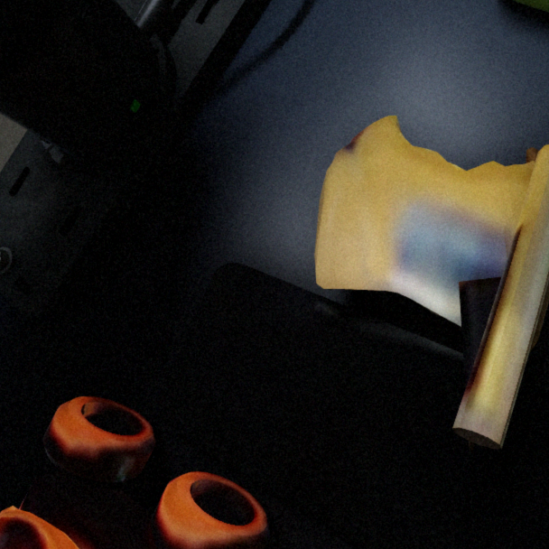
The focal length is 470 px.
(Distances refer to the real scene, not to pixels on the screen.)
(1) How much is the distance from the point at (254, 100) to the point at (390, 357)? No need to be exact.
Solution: about 12 cm
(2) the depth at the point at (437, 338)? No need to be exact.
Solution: about 16 cm
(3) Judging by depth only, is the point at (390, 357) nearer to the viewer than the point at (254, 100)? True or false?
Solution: true
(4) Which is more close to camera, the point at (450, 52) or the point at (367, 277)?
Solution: the point at (367, 277)
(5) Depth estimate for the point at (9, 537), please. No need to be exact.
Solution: about 12 cm
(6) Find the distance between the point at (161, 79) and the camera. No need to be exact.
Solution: about 19 cm
